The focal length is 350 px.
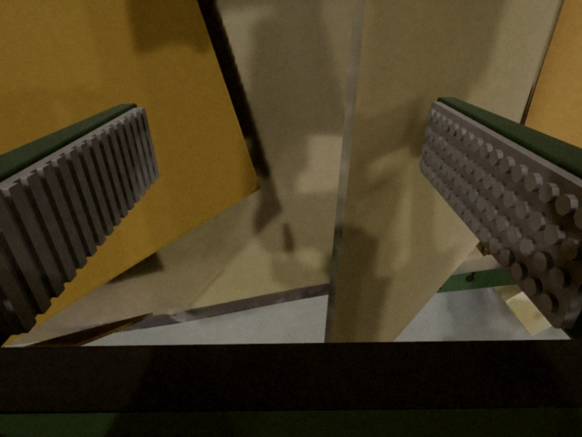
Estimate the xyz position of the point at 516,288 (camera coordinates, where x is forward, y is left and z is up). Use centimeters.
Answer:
(150.8, -96.7, -30.1)

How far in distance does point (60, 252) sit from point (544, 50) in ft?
0.80

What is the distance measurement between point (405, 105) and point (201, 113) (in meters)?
0.18

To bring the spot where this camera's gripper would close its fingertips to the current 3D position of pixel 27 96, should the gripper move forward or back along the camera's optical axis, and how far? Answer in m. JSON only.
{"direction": "forward", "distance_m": 0.064}

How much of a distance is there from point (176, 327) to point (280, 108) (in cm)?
160.6

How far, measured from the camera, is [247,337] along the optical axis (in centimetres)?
177.7

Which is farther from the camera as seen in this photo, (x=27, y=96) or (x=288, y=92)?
(x=288, y=92)

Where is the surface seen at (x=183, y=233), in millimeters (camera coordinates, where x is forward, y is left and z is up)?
(259, 79, -11)

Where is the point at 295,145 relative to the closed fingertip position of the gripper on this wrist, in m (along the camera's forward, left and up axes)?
(0.269, -0.006, 0.051)

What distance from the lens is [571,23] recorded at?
21.7 centimetres

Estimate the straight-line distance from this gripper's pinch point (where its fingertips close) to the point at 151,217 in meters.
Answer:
0.16

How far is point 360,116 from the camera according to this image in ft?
0.29

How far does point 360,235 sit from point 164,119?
177 millimetres

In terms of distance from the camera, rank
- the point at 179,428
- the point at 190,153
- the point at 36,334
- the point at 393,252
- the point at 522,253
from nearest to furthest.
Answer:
the point at 179,428 → the point at 522,253 → the point at 393,252 → the point at 190,153 → the point at 36,334

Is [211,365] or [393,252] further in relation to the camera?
[393,252]

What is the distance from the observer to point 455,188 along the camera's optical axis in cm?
8.8

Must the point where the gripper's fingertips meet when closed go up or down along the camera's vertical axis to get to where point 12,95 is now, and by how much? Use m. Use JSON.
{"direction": "up", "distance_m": 0.032}

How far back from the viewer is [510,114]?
0.19 m

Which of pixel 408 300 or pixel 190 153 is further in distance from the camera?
pixel 190 153

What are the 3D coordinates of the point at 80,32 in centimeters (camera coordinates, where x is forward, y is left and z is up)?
(19.4, 11.6, 10.3)

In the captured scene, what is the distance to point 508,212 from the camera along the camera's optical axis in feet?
0.22

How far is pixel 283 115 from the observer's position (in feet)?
1.22

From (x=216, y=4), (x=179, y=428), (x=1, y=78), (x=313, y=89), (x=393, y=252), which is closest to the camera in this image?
(x=179, y=428)

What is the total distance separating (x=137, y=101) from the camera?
0.724ft

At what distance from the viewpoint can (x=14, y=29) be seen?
0.17m

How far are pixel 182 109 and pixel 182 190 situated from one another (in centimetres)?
5.5

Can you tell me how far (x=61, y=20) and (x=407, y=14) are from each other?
18.9cm
